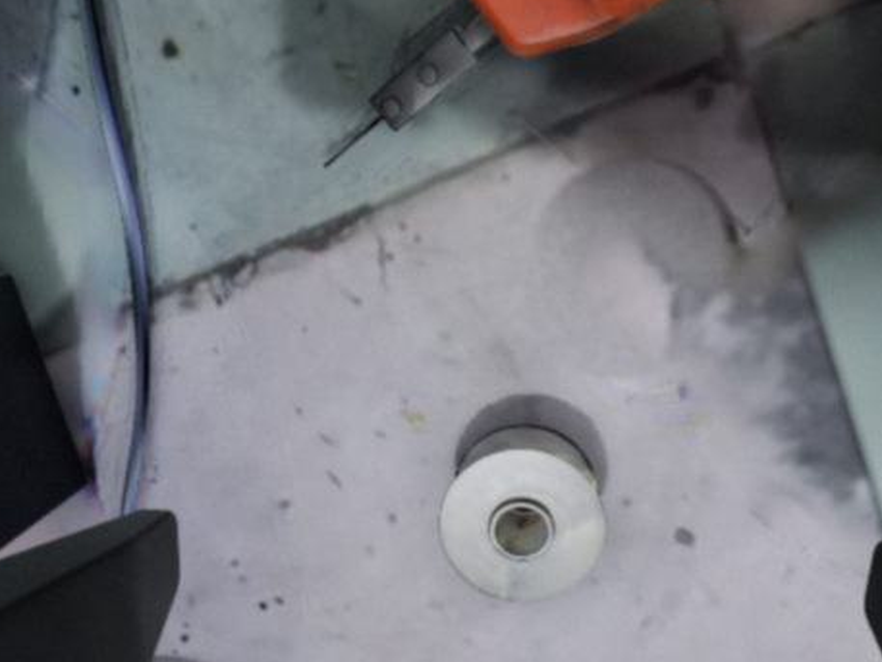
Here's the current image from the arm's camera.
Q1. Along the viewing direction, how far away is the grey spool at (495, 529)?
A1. 25.5 centimetres

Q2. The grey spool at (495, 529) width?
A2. 4.8 centimetres

